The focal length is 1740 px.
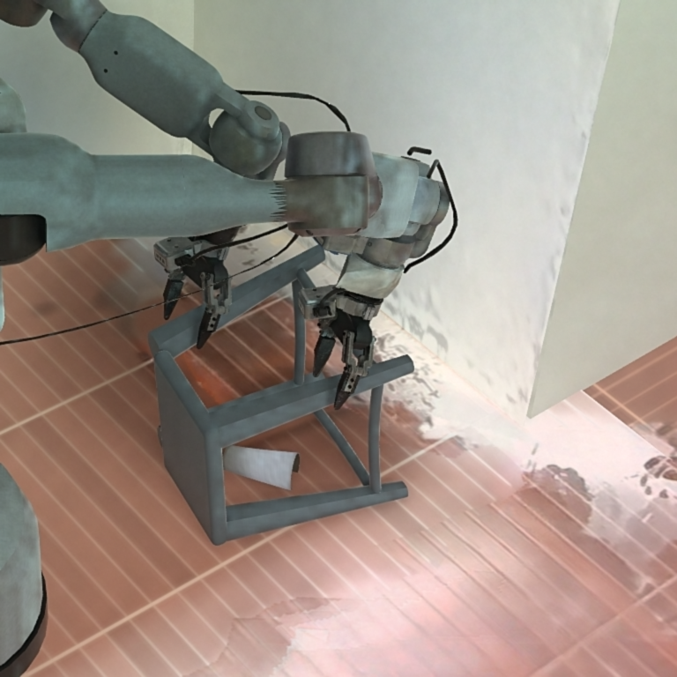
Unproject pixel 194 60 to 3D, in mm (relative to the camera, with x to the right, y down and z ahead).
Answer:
(-192, -370, 2312)

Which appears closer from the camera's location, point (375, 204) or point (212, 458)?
point (375, 204)

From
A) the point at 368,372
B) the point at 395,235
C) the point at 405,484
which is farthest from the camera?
the point at 405,484

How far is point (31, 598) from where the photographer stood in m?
2.153

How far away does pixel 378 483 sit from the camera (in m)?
2.509

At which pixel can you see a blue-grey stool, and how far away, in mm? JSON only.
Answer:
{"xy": [200, 450], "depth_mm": 2331}

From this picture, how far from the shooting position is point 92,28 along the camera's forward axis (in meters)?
2.284

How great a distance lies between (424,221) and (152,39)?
0.438 meters

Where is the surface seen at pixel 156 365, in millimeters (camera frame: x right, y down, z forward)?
(-251, 37, 2392)

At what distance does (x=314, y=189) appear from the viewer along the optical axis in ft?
6.034

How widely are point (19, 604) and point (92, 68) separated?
2.341ft

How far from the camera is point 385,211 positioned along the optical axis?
2.018 metres

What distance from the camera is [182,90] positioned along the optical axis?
228.7cm

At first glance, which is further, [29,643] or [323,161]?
[29,643]

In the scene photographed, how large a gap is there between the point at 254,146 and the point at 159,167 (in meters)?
0.496

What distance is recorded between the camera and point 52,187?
5.775ft

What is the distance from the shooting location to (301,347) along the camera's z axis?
8.554ft

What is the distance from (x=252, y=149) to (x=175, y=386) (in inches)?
13.26

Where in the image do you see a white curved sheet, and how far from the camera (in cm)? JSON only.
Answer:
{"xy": [263, 471], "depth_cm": 253.8}
